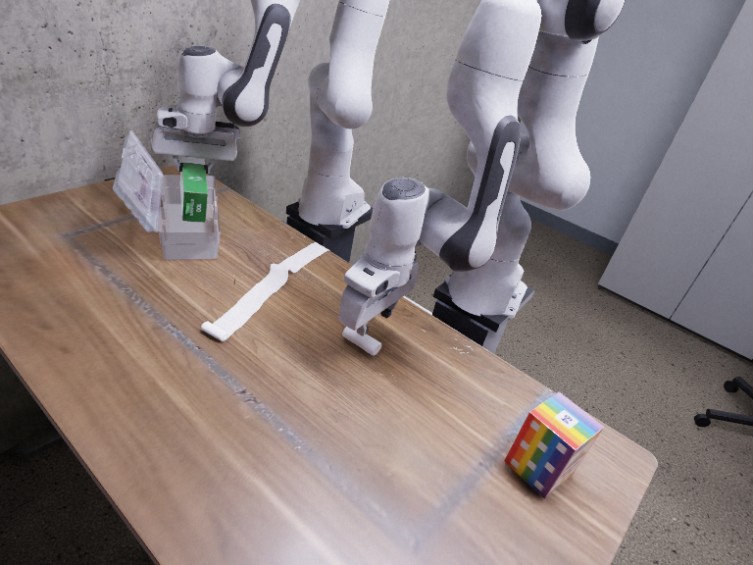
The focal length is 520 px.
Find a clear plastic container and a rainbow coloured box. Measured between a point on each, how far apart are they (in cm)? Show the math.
Clear plastic container: at (139, 178), depth ≈ 125.0 cm
Rainbow coloured box: at (537, 462), depth ≈ 81.5 cm
Difference in the image plane ≈ 96.4 cm
Depth difference = 125.0 - 81.5 = 43.5 cm
Straight-line distance = sqrt(difference in the image plane^2 + depth difference^2) = sqrt(96.4^2 + 43.5^2) = 105.8 cm
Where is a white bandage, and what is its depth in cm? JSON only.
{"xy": [281, 275], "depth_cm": 120.0}
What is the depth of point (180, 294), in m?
1.11
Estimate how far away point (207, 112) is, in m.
1.18
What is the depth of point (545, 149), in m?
0.94
